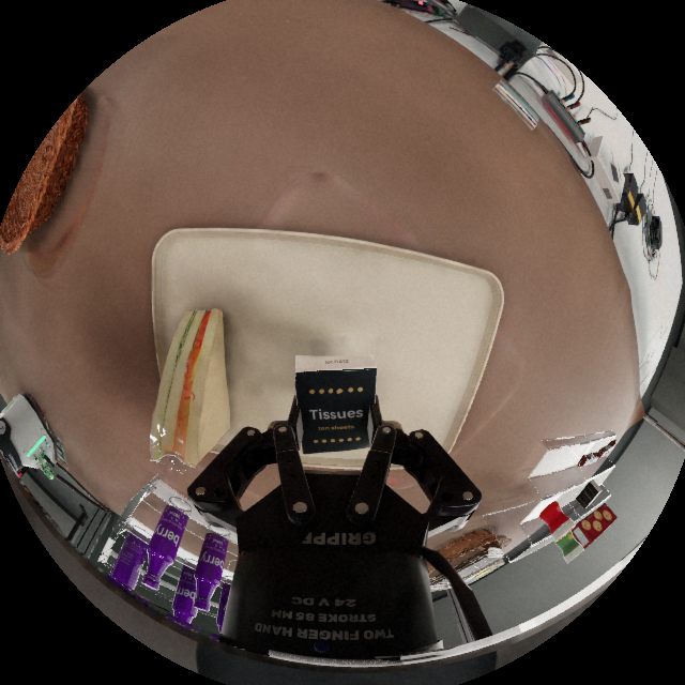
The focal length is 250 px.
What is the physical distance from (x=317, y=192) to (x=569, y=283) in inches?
14.46

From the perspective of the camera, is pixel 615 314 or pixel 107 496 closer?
pixel 615 314

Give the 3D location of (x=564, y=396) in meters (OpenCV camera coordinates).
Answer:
(0.414, 0.101, 0.326)

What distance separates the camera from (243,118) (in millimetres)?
164

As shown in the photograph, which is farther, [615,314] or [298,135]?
[615,314]

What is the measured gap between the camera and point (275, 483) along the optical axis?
31.9cm

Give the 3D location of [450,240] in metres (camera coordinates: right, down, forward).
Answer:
(0.111, -0.106, 0.226)

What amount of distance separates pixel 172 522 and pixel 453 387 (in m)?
0.487

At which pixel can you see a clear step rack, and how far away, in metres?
(532, 535), 0.287 metres

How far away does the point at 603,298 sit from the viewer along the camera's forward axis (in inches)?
10.51

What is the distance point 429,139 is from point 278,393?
320 mm

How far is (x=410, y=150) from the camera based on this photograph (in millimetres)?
191

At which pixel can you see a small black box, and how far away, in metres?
[329,417], 0.167 metres

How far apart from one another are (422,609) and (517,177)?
0.372 meters

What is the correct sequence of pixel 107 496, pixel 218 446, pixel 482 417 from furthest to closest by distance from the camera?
pixel 107 496, pixel 482 417, pixel 218 446

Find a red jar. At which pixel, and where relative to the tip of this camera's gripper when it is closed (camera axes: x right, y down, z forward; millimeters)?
(549, 517), offset (432, 314, 108)

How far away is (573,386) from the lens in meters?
0.322

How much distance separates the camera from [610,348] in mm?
309

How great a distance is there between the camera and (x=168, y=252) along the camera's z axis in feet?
0.658

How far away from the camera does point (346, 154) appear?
19.0cm

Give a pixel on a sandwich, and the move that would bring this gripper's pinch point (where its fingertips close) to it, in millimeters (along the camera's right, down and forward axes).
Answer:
[201,398], offset (-113, 0, -3)
